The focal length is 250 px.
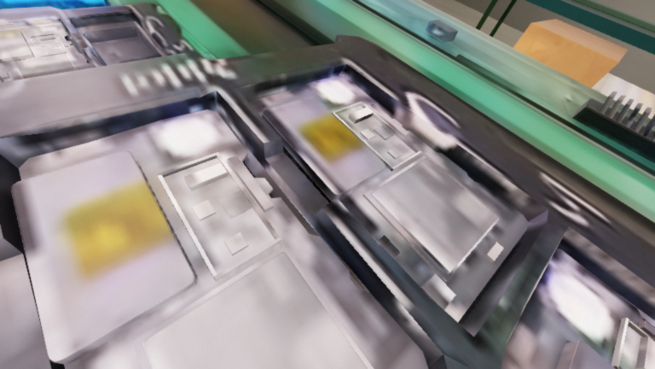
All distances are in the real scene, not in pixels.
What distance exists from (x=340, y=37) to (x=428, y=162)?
0.399 ft

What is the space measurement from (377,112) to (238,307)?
115 mm

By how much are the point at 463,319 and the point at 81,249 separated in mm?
117

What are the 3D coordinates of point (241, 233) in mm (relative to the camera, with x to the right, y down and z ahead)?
(-29, 16, 83)

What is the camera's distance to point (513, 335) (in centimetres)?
8.1

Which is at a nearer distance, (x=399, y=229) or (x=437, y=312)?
(x=437, y=312)

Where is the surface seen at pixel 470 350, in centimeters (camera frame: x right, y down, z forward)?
(3.8, 4.5, 6.7)

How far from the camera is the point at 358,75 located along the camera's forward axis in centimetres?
15.4

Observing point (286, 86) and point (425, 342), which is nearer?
point (425, 342)

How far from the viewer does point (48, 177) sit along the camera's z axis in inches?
3.06

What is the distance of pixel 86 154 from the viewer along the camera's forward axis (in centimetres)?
9.0

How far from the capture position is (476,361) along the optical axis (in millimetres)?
65

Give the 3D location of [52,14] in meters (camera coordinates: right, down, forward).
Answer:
(-0.355, -0.219, 0.321)

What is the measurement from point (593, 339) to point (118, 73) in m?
0.21

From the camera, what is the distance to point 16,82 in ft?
0.31

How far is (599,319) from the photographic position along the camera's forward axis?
0.09 m

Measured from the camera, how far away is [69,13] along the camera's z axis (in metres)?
0.33

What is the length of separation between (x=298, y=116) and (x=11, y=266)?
10.3 cm

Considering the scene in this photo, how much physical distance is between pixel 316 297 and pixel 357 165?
0.06m

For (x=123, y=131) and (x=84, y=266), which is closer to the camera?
(x=84, y=266)

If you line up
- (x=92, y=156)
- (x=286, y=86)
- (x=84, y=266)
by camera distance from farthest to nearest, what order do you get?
(x=286, y=86), (x=92, y=156), (x=84, y=266)

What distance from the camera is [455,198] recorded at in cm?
10.9

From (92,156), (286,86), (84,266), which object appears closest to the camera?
(84,266)
